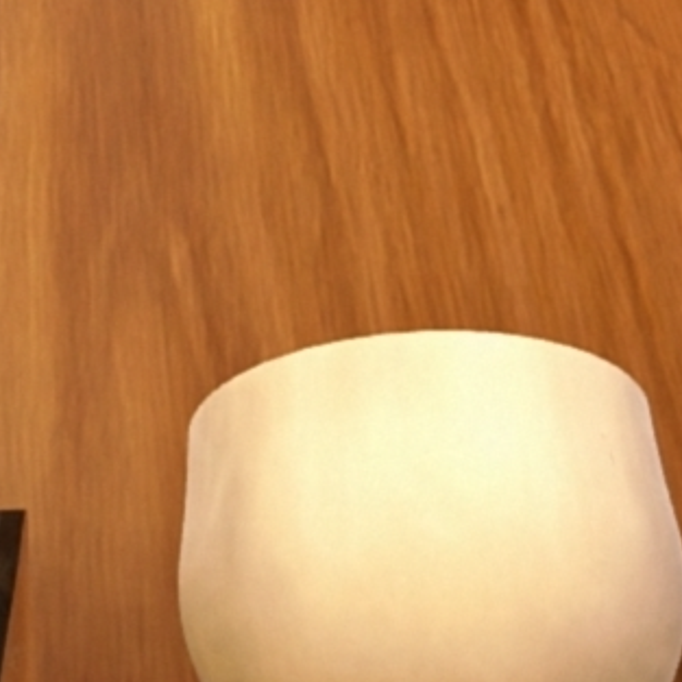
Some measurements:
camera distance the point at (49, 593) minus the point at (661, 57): -5.0 centimetres
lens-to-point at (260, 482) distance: 14.9 centimetres
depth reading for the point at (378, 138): 22.3 centimetres
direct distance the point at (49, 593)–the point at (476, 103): 9.0 centimetres
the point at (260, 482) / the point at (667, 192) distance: 9.5 centimetres
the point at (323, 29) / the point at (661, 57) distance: 4.8 centimetres
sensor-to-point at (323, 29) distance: 23.3 centimetres
